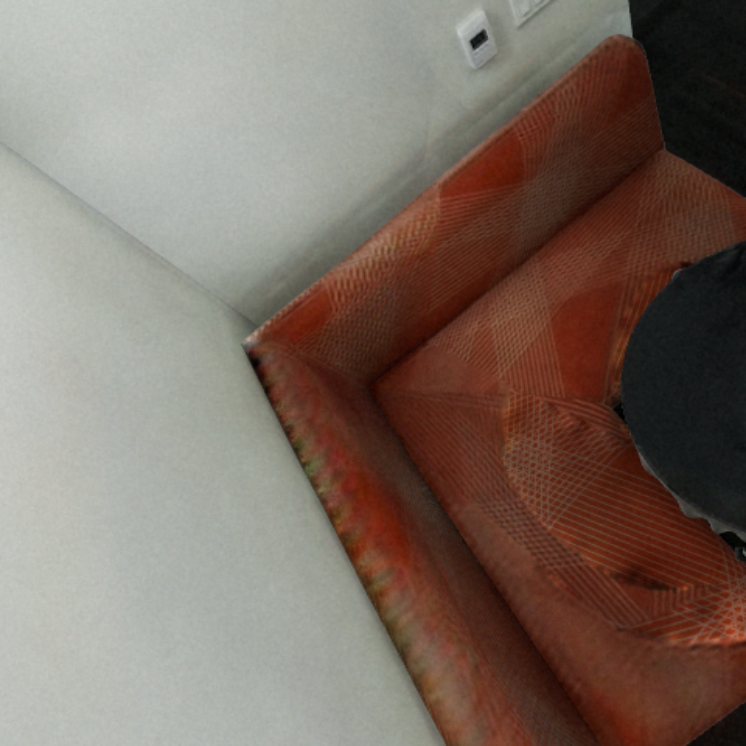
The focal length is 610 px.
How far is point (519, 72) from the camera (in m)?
1.723
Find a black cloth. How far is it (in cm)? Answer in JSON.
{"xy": [737, 434], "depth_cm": 112.2}
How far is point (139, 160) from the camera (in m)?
1.364
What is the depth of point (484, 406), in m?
1.642
